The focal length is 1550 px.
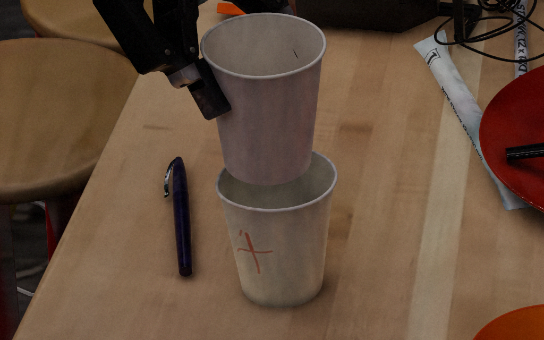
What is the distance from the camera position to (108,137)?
1814 millimetres

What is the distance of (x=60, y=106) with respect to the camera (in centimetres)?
187.1

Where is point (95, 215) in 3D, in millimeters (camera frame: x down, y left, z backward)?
(34, 131, -1151)

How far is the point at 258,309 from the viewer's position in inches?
41.42

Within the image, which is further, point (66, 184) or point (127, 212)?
point (66, 184)

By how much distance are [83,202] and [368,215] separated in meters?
0.21

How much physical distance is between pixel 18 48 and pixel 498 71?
2.832ft

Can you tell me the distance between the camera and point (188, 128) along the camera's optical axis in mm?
1244

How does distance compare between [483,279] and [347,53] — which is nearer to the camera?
[483,279]

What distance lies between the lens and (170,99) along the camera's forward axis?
1283 mm

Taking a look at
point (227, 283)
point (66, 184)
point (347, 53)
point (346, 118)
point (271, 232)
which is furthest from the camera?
point (66, 184)

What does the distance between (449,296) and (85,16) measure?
1.10 meters

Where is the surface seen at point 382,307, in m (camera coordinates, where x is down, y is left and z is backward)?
(0.093, -0.075, -1.048)

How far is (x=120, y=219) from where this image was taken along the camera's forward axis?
114.5 centimetres

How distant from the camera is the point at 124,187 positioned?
1180 millimetres

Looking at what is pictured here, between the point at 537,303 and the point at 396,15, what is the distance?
38.0 centimetres

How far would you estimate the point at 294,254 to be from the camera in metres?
1.02
